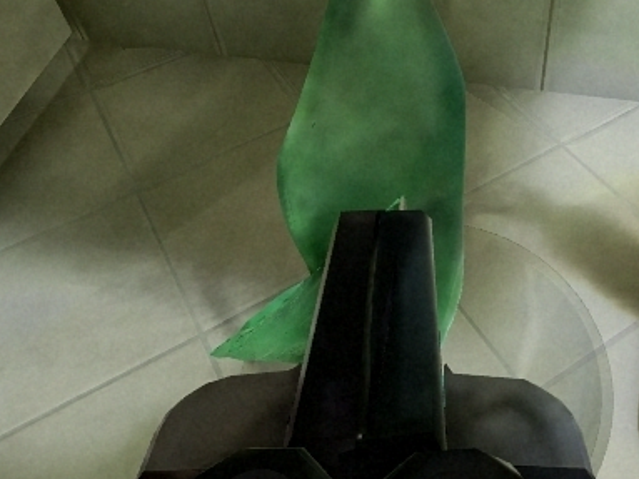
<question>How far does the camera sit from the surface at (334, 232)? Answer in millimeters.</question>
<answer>Roughly 80 mm from the viewpoint.</answer>
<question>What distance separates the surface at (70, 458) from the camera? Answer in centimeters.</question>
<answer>The camera is 30.2 cm from the surface at (70, 458).</answer>
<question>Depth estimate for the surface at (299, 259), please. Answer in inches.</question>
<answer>It's 13.5 in away.</answer>
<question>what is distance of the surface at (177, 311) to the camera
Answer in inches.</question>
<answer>The depth is 13.3 in.</answer>
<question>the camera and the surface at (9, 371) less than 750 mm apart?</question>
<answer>yes</answer>
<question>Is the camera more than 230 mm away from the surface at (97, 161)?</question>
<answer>yes</answer>
